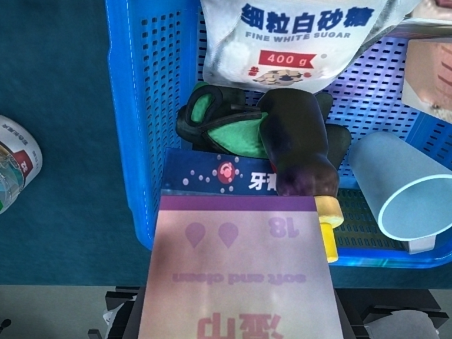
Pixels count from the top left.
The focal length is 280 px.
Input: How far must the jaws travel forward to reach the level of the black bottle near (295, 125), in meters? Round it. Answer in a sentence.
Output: Counting only the direction the gripper points, the black bottle near (295, 125) is ahead of the jaw tips by 0.15 meters.
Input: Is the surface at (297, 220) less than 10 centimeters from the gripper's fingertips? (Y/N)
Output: Y
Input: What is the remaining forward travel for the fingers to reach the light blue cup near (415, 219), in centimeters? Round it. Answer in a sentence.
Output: Along the tool axis, the light blue cup near (415, 219) sits beyond the tool tip by 15 centimeters.
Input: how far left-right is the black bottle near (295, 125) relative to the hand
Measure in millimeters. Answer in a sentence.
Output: The lateral shift required before the jaws line up with the black bottle near (295, 125) is 56 millimeters to the right.
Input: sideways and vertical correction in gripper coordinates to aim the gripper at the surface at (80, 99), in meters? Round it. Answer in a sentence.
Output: The alignment correction needed for the surface at (80, 99) in the gripper frame is 0.16 meters to the left and 0.04 meters up.
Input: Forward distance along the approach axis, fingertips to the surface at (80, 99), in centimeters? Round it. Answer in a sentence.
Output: Ignoring sideways offset, the surface at (80, 99) is ahead of the fingertips along the gripper's axis by 22 centimeters.
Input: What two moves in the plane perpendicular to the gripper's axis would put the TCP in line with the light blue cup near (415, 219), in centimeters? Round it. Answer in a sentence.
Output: The alignment correction needed for the light blue cup near (415, 219) in gripper coordinates is 19 centimeters to the right and 7 centimeters down.
